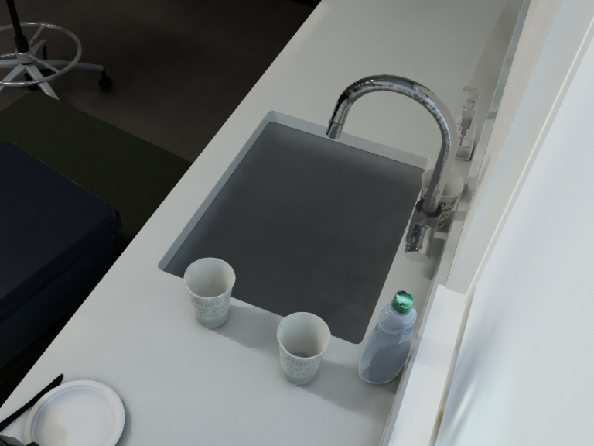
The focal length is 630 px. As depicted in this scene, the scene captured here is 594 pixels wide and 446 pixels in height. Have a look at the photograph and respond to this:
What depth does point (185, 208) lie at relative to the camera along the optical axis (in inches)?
53.16

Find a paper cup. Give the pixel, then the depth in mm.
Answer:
[297,365], 1024 mm

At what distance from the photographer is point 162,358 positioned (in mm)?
1107

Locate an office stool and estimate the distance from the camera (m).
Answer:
(33, 83), 2.577 m

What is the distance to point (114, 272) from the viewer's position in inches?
48.13

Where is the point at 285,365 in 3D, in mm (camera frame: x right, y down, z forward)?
(-20, 237, 1055)

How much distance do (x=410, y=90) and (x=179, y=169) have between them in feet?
2.50

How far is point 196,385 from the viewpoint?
1.08 metres

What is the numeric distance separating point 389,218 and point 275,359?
0.47 meters

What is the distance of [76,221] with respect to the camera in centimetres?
125.6

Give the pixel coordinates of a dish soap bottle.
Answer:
(395, 339)

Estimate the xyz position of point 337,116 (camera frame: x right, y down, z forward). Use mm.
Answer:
(75, -196, 1171)

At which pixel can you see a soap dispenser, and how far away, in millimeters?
(465, 131), 1472 millimeters

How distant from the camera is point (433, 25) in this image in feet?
6.37

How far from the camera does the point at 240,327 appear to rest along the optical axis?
1160mm

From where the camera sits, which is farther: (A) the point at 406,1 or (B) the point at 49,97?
(A) the point at 406,1

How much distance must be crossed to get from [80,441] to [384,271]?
0.66 m

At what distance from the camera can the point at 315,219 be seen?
1410 mm

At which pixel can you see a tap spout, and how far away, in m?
[340,111], 1.159 m

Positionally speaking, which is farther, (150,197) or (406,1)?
(406,1)

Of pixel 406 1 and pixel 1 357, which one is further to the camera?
pixel 406 1

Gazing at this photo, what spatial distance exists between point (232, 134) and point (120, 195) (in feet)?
1.05
